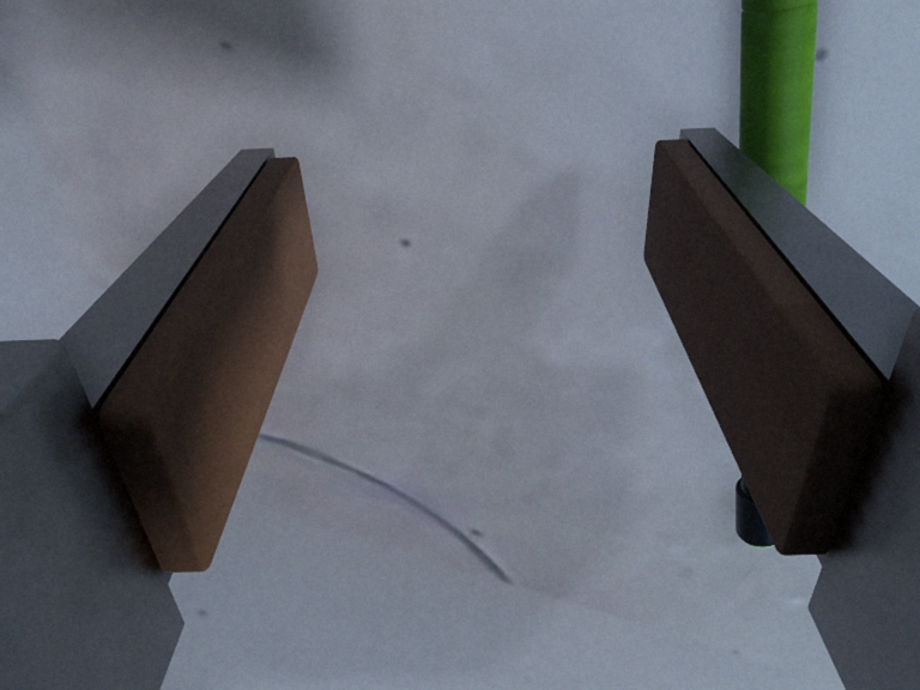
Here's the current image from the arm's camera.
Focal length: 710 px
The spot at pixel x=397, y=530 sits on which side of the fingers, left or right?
left

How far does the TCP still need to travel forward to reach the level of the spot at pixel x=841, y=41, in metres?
~0.032 m

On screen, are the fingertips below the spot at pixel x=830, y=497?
no

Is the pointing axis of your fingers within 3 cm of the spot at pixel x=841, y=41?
no

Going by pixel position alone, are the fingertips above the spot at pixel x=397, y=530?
yes

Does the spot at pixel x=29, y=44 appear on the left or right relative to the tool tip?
left

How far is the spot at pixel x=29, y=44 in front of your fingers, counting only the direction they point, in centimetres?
~3.4 cm

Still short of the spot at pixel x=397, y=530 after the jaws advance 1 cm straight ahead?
yes

